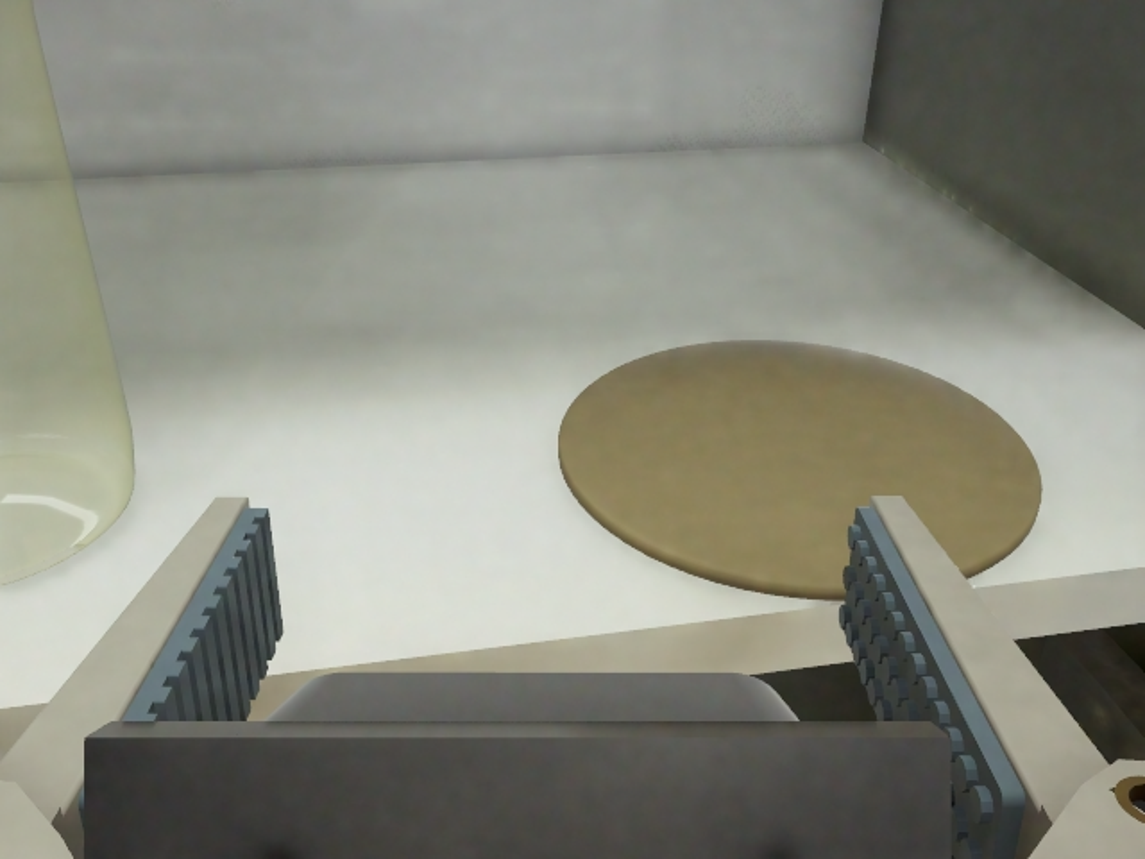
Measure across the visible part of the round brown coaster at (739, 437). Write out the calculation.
Real size ≈ 9.7 cm
Opposite edges: (558, 440), (1040, 500)
Size in the image = sqrt((1040 - 558)^2 + (500 - 440)^2) = 486 px
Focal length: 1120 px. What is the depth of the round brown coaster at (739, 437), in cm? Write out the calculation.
Depth = focal length * real size / size in the image = 1120 * 9.7 / 486 = 22.4 cm
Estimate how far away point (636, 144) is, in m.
0.432
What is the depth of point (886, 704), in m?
0.129
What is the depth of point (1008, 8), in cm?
34.4
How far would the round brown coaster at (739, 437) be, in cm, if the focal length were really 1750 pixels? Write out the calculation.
Depth = focal length * real size / size in the image = 1750 * 9.7 / 486 = 34.9 cm
